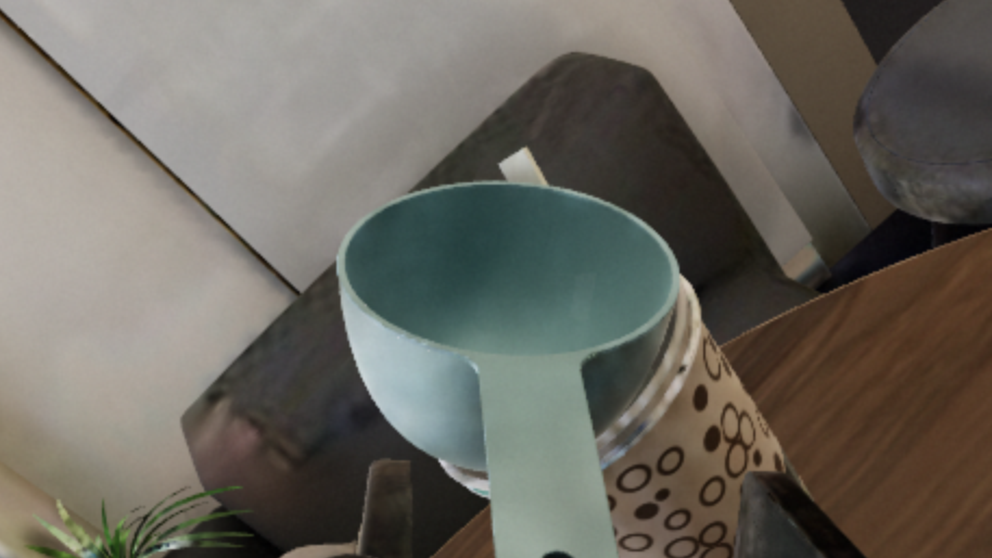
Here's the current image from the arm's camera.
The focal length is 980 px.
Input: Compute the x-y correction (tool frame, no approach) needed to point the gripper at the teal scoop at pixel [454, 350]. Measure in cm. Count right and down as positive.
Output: (-1.8, -1.0)
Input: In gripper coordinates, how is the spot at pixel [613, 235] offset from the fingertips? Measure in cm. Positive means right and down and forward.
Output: (3.1, -2.6, 13.2)
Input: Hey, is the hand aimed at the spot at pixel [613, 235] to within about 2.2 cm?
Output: No
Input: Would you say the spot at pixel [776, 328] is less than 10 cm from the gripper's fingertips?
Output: No
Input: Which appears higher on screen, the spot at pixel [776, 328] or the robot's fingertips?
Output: The spot at pixel [776, 328]
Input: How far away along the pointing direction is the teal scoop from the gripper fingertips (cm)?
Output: 6.4
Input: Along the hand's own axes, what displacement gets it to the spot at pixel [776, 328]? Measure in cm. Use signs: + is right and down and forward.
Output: (12.2, 3.0, 24.0)
